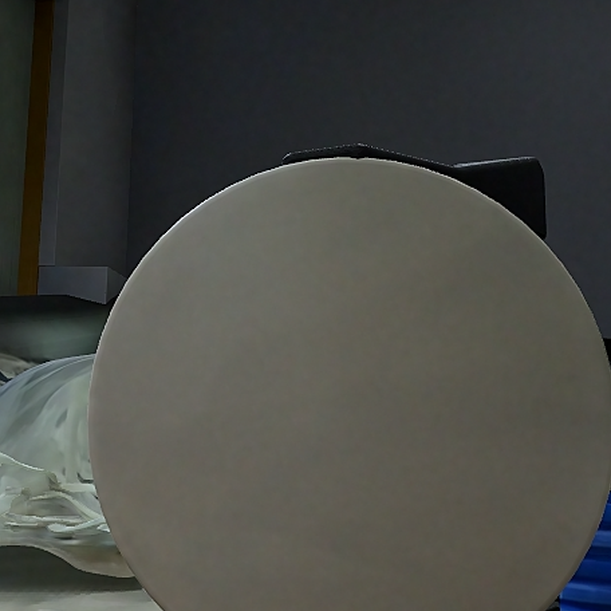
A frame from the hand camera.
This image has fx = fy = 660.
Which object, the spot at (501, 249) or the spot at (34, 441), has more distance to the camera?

the spot at (34, 441)

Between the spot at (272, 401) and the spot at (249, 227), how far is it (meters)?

0.027m

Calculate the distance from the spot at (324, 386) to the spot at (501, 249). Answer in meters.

0.035m

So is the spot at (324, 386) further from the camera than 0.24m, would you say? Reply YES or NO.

NO

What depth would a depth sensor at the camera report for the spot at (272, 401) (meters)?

0.099m

